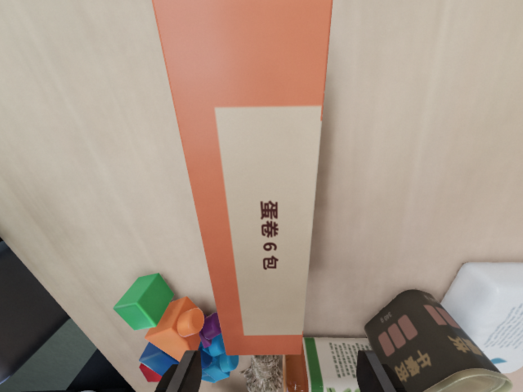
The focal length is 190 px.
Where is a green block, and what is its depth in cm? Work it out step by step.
Pixel: (150, 301)
Edges: (130, 287), (162, 315)
Span in the image = √((162 - 130)² + (315 - 287)²) = 43 px
Actual span ≈ 4.7 cm
Distance from the camera = focal length × actual span / span in the image = 190 × 4.7 / 43 = 20.8 cm
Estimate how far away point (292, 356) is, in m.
0.239
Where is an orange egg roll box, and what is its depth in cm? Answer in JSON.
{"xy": [251, 118], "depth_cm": 7.3}
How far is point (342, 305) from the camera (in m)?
0.240
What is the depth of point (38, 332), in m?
0.342
